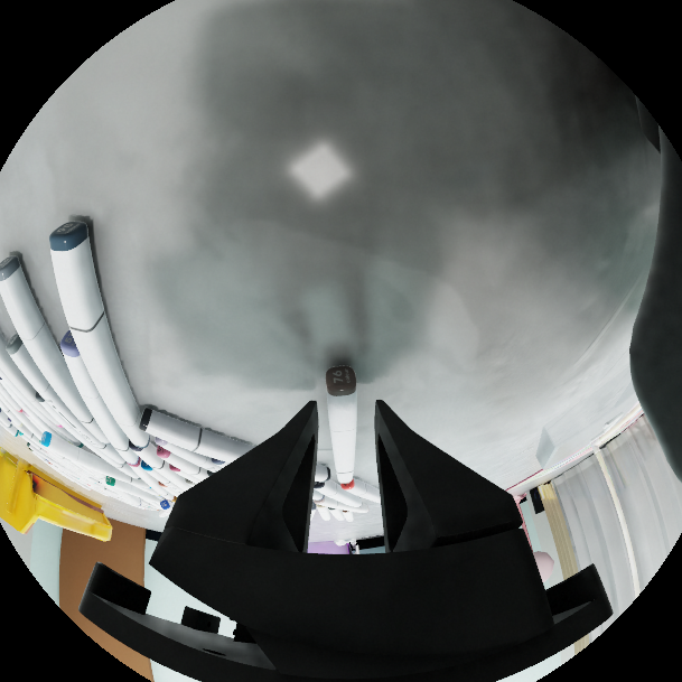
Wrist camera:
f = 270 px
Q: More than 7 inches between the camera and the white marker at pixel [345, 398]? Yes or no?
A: no
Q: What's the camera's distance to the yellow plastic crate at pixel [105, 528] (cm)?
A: 48 centimetres
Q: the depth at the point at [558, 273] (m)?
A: 0.09 metres
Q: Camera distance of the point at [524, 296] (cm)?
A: 10 centimetres
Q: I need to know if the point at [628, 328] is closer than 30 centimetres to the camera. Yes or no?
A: yes
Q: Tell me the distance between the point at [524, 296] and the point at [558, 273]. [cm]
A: 2 centimetres
